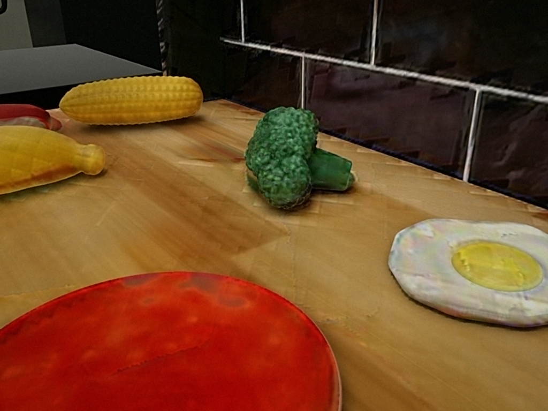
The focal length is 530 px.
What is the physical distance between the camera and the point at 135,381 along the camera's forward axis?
140 millimetres

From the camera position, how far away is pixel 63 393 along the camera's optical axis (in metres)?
0.136

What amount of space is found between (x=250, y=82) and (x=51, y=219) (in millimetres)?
206

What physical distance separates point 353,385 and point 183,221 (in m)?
0.115

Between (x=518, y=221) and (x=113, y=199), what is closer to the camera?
(x=518, y=221)

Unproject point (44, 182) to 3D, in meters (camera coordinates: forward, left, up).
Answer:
(0.261, 0.114, 0.011)

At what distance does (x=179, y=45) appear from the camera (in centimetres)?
39.3

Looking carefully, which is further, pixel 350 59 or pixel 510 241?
pixel 350 59

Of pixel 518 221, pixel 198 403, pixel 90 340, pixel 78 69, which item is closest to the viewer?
pixel 198 403

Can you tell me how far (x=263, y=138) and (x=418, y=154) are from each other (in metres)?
0.096

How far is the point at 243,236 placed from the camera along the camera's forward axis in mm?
216

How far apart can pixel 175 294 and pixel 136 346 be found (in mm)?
20

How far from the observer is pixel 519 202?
0.245m

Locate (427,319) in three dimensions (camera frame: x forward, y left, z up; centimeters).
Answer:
(16.6, -4.8, -3.6)

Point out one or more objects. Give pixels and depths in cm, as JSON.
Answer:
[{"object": "toy fried egg", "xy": [432, 274], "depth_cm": 17.8}, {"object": "yellow corn", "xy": [87, 104], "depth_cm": 34.0}, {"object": "green broccoli", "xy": [282, 138], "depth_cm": 23.2}, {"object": "yellow banana", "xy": [59, 158], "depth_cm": 25.8}]

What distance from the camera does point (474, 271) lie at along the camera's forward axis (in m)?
0.174

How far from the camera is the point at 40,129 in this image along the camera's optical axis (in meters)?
0.259

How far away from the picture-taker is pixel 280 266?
195mm
